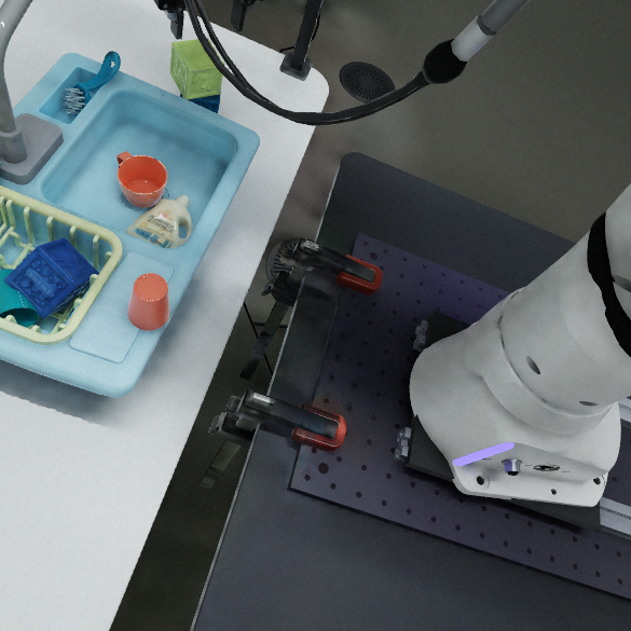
Question: Which has the larger distance to the camera, the orange cup seen at x=148, y=293 or the orange mug seen at x=134, y=173?
Answer: The orange mug

Question: Estimate the camera's range to the blue utensil seen at x=80, y=100.
Answer: 685 millimeters

Question: Along the viewing direction, how far away is the dark blue block seen at x=40, y=278?
Answer: 559 millimeters

Question: does the spot at pixel x=376, y=184 exceed 1000 millimeters in distance from the camera
(Y/N)
Answer: N

Question: Tell me if the spot at pixel x=586, y=222 is farther away than the spot at pixel x=78, y=56. (Y/N)
Answer: Y

